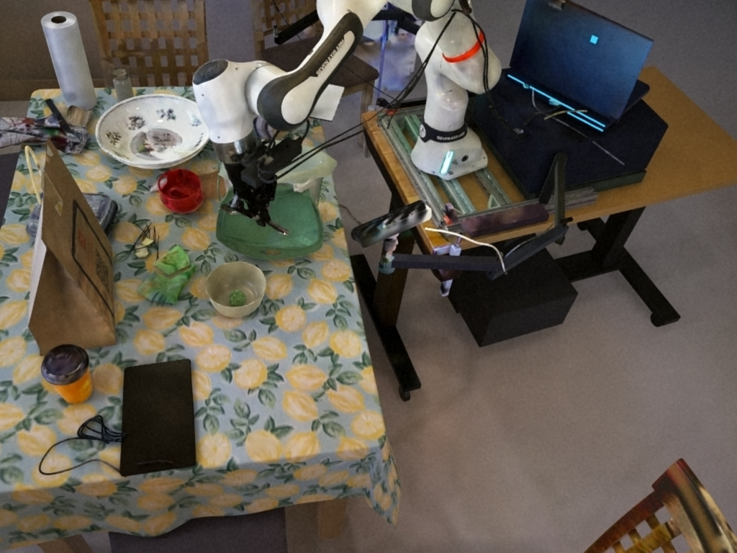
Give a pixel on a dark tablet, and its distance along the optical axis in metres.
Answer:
[145, 399], 1.445 metres

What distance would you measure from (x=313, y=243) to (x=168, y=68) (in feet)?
3.971

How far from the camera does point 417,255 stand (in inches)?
54.86

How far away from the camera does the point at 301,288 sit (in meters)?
1.695

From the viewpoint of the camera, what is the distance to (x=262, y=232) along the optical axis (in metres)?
1.676

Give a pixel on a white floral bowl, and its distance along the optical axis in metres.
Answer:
(160, 135), 2.016 metres

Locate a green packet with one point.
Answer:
[155,287]

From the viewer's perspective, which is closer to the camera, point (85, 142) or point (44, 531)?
point (44, 531)

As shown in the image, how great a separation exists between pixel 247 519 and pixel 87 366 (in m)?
0.549

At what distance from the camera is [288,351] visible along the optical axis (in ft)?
5.144

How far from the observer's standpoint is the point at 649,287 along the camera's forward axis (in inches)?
105.86

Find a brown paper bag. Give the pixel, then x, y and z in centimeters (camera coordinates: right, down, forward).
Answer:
(60,297), at (-66.0, 4.6, 141.4)

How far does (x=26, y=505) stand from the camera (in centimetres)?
135.7

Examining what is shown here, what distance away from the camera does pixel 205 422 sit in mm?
1431

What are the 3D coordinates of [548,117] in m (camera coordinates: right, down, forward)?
(0.475, -0.420, 1.737)

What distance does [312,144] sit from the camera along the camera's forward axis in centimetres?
207.0

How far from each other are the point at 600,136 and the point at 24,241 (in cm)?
154.8

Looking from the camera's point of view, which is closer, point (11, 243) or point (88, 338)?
point (88, 338)

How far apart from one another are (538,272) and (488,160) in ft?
1.932

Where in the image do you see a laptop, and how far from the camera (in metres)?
[581,70], 1.752 metres

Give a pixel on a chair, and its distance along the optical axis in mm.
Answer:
[96,10], 2305 mm

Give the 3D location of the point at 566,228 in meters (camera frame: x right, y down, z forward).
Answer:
(0.458, -0.111, 1.529)

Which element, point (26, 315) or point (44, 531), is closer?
point (44, 531)
